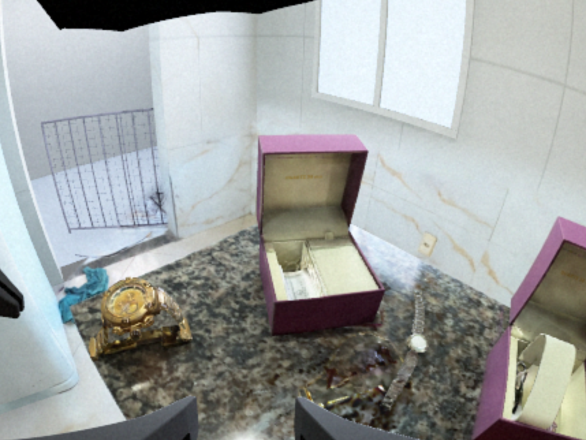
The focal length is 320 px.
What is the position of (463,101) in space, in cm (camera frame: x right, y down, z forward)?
(73.6, -48.2, 116.9)

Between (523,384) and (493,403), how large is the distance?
0.083m

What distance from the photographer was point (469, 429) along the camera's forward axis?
0.215 m

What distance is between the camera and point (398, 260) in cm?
42.2

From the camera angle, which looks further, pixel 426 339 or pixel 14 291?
pixel 426 339

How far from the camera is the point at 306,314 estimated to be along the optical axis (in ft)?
0.969

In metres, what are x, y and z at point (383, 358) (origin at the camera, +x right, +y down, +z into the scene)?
(0.090, 0.135, 0.287)

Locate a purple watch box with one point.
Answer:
[581, 258]

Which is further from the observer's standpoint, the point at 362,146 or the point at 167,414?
the point at 362,146

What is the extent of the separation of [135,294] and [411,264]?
0.340m

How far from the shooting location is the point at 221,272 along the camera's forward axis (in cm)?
37.9

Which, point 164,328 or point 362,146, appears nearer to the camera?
point 164,328

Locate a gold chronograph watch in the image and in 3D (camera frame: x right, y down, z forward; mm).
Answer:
(122,299), at (-144, 71, 242)

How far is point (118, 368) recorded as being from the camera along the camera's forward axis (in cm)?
24.5

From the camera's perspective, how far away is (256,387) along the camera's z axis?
0.831 feet

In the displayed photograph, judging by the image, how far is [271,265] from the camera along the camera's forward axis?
32.9 cm

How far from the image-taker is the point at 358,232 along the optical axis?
47.4 centimetres

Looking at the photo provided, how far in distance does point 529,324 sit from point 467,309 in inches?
3.87

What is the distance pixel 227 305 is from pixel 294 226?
119mm
